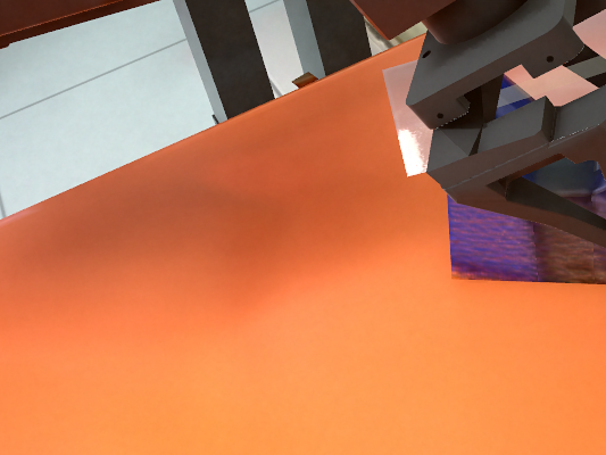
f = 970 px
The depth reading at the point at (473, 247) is 0.420 metres.
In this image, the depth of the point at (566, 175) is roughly 0.397 metres.
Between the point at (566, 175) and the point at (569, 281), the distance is 0.050 metres.
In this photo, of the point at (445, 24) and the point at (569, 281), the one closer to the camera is the point at (445, 24).
